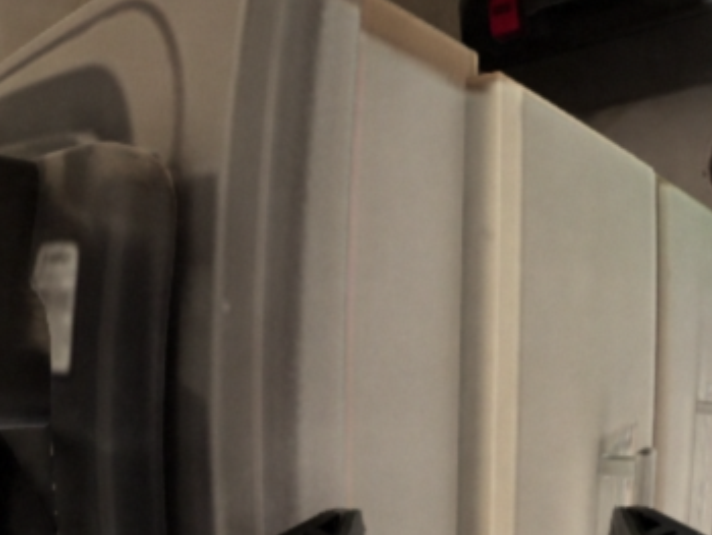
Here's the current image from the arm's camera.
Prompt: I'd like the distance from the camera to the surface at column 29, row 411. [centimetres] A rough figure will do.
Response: 14 cm

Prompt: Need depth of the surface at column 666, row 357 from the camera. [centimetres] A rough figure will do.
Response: 32 cm

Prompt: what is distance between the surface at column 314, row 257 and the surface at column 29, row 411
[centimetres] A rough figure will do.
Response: 8 cm

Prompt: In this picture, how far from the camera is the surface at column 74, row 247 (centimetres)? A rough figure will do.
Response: 13 cm

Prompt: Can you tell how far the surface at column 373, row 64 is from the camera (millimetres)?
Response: 163 mm

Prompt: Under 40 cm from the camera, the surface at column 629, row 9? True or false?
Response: false

